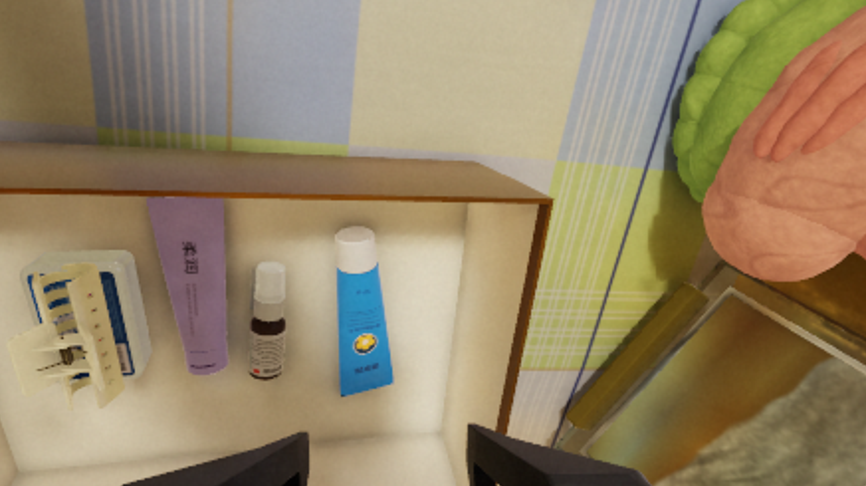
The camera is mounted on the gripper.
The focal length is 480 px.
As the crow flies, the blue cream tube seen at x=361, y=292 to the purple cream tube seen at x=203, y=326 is 10.8cm.
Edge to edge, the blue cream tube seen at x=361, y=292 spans 3.4cm.
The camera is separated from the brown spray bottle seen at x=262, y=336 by 33.1cm.
